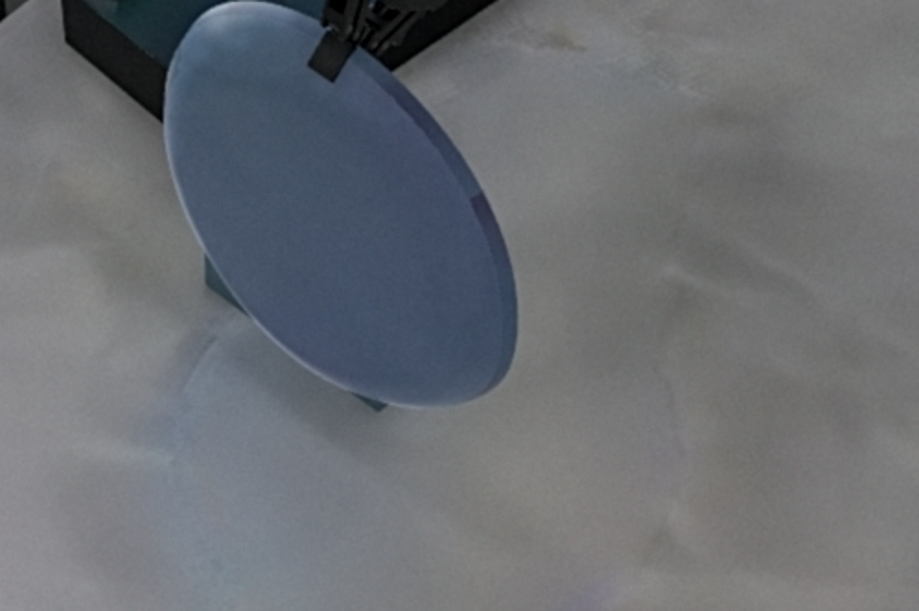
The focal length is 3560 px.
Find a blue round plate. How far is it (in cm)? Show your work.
Location: (323, 264)
Opposite edges: (200, 18), (473, 400)
Span in pixels = √((473 - 200)² + (400 - 18)²) = 470 px
Real span ≈ 24.4 cm
Distance = focal length × real span / span in pixels = 3560 × 24.4 / 470 = 184.8 cm
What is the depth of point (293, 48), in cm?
177.8
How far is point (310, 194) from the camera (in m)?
1.81
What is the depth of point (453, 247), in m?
1.76
